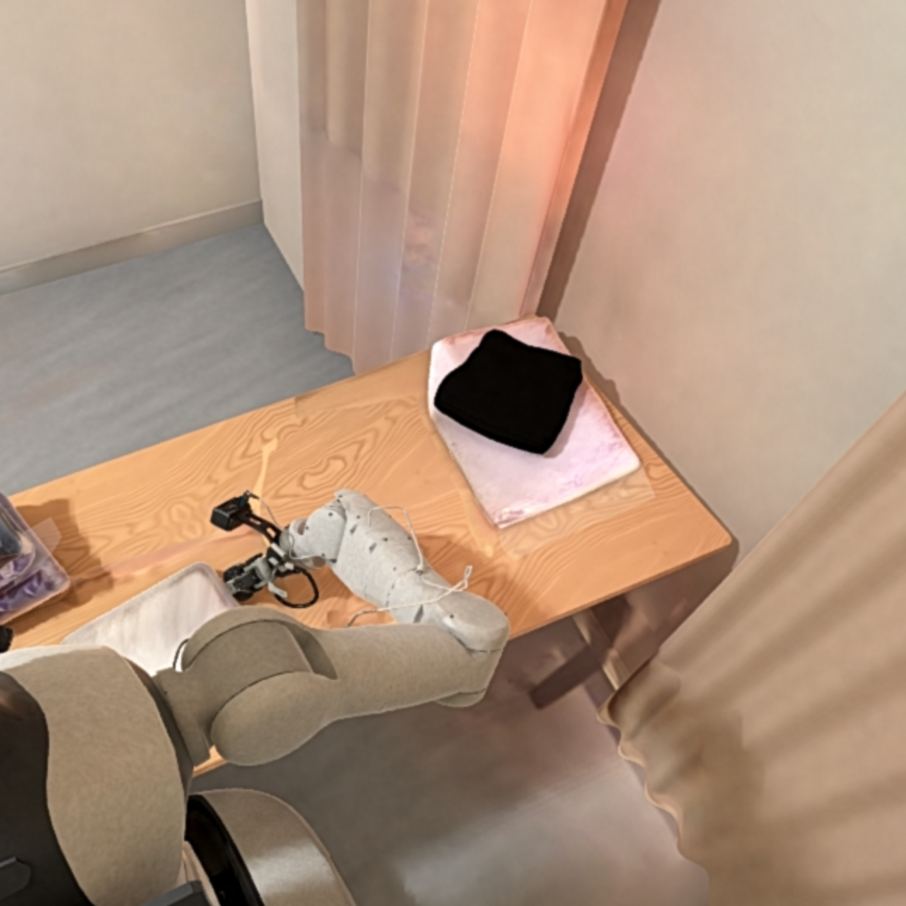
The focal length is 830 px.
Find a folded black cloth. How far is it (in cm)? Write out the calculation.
Position in the image: (506, 370)
Endpoints: (456, 367), (568, 412)
Apparent size = sqrt((568 - 456)^2 + (412 - 367)^2) = 121 px
Physical size ≈ 21.6 cm
Distance = focal length * physical size / apparent size = 830 * 21.6 / 121 = 148.2 cm
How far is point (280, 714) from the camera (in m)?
0.74
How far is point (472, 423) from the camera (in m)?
1.49
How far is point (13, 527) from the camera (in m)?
1.27
